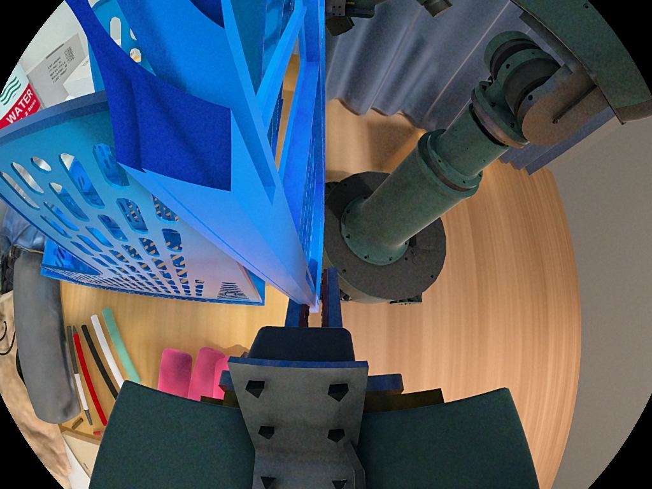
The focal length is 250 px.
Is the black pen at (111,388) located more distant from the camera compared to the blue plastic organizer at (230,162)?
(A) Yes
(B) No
(A)
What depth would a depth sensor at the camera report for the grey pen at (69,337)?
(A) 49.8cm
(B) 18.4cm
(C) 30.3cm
(B)
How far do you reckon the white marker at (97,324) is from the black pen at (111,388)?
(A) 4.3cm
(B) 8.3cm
(B)
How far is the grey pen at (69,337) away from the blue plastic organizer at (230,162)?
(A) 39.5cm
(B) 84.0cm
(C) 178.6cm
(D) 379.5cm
(A)
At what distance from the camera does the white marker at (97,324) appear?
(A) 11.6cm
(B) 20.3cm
(B)
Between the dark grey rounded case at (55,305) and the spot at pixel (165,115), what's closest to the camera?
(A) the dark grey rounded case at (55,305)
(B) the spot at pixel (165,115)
(B)
